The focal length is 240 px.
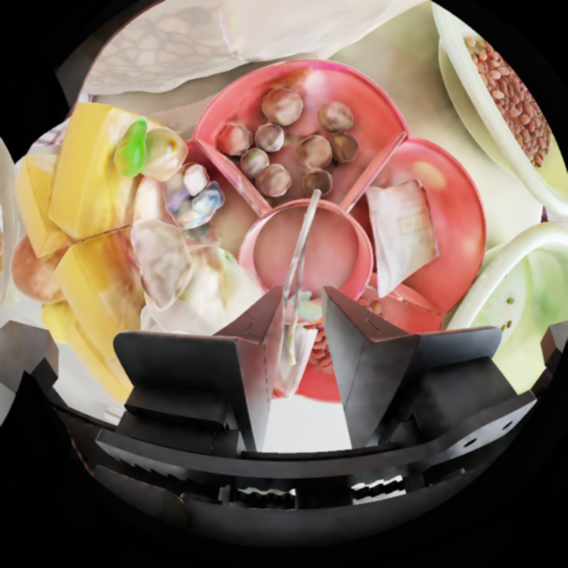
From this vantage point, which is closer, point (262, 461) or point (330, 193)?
point (262, 461)

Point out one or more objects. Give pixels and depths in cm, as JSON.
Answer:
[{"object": "wrapped sweets", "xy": [200, 205], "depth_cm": 14.6}, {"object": "snack packet", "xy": [406, 245], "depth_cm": 15.5}]

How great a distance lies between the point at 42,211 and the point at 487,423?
26.1 centimetres

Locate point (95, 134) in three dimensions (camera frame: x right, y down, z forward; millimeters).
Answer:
(-117, -92, 93)

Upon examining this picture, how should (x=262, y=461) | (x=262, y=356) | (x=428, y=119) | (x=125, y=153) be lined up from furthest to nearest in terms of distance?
(x=428, y=119)
(x=125, y=153)
(x=262, y=356)
(x=262, y=461)

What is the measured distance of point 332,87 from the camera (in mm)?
126

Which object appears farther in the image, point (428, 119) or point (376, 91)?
point (428, 119)

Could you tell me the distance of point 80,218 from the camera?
0.116 metres

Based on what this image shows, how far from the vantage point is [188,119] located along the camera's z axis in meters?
0.169

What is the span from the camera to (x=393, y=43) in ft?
0.397

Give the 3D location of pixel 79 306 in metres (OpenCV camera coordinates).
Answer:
(-0.162, 0.018, 0.139)

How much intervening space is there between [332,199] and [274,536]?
19.3 centimetres

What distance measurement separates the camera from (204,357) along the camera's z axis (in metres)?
0.040

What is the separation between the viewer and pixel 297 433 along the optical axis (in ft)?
3.179

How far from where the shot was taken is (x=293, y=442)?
1003mm

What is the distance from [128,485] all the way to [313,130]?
207 mm

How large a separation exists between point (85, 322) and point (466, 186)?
1.011ft

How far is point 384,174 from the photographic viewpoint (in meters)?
0.167
